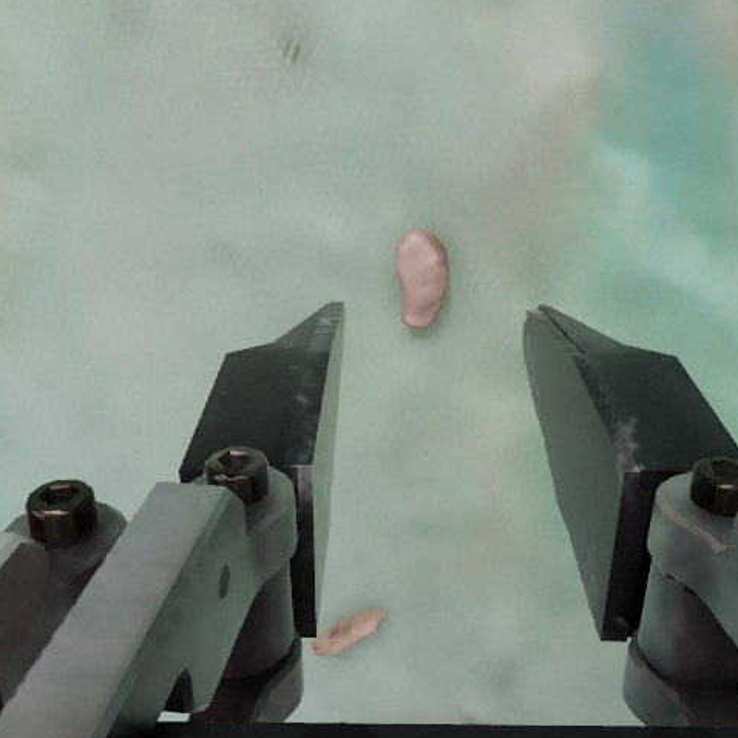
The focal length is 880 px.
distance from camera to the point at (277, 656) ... 0.078 meters.
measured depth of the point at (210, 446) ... 0.085 meters.
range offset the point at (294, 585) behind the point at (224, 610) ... 0.025 meters.
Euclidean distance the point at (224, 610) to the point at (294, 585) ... 0.025 meters.
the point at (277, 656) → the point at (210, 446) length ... 0.020 meters.
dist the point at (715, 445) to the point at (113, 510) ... 0.056 meters.
